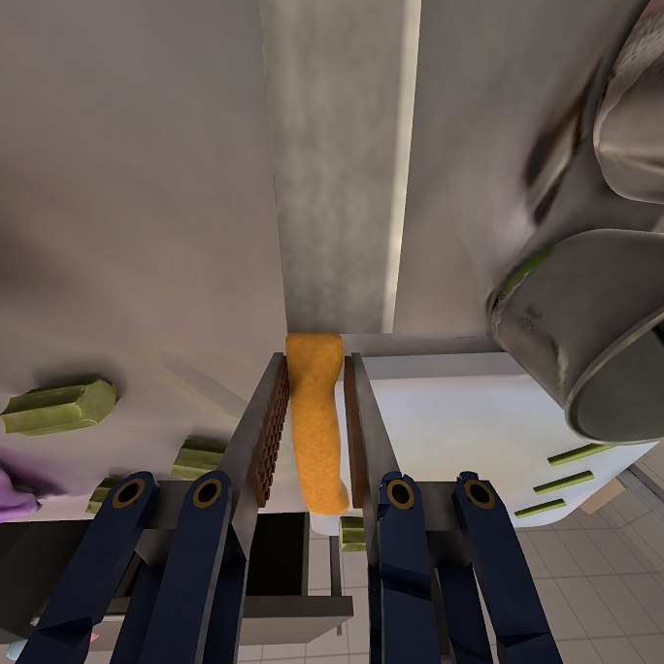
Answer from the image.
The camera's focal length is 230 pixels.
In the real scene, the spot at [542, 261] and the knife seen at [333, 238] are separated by 16.0 cm, point to point.
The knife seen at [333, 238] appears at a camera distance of 8.0 cm.
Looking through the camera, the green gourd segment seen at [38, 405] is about 18.9 cm away.
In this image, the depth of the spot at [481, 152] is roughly 12.6 cm.
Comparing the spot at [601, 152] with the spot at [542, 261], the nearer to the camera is the spot at [601, 152].
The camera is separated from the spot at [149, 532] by 5.5 cm.
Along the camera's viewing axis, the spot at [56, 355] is 19.5 cm out.
